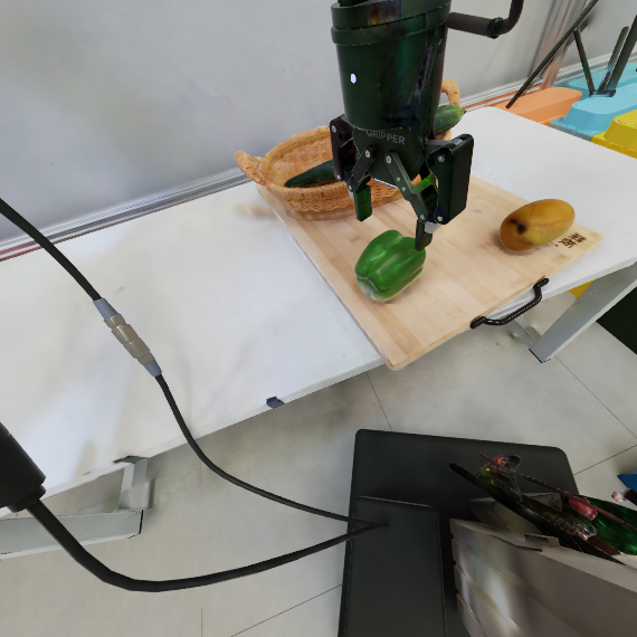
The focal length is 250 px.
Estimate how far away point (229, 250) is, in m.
0.490
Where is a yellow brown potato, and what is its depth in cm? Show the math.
Pixel: (530, 224)
Edge pixels: (527, 204), (546, 243)
Size in pixels = sqrt((546 - 527)**2 + (243 - 204)**2) = 43 px
Physical size ~ 5.7 cm
Distance = focal length * physical size / size in pixels = 250 * 5.7 / 43 = 33.1 cm
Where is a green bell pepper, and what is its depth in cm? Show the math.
Pixel: (380, 260)
Edge pixels: (367, 244), (408, 285)
Size in pixels = sqrt((408 - 367)**2 + (285 - 244)**2) = 58 px
Physical size ~ 7.5 cm
Distance = focal length * physical size / size in pixels = 250 * 7.5 / 58 = 32.3 cm
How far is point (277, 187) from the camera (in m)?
0.418
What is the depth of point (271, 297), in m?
0.401
